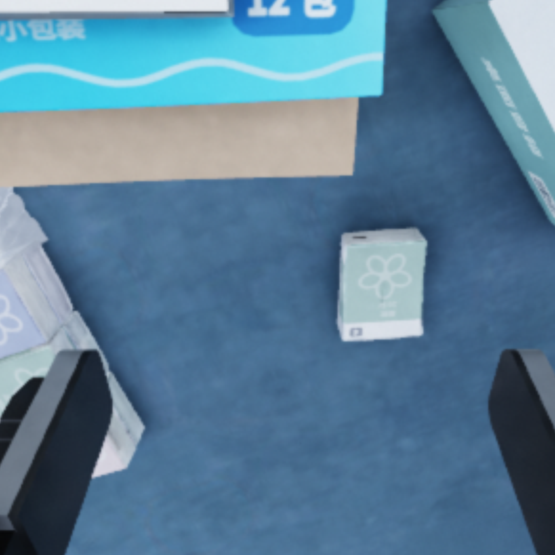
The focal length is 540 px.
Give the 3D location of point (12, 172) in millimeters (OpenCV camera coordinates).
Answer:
(-90, -37, 186)

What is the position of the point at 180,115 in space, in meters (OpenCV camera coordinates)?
(-0.032, -0.055, 0.178)

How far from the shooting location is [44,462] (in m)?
0.095

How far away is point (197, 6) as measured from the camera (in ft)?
0.320

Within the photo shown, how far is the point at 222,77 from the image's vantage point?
12.7 cm

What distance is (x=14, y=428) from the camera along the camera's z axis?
10.4 cm

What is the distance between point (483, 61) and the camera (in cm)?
26.8

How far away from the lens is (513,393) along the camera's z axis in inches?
4.28

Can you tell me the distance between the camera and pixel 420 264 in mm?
343

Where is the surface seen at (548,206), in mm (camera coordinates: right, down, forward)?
(172, -46, 333)

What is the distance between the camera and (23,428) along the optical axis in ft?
0.325

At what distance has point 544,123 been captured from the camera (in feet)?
0.786
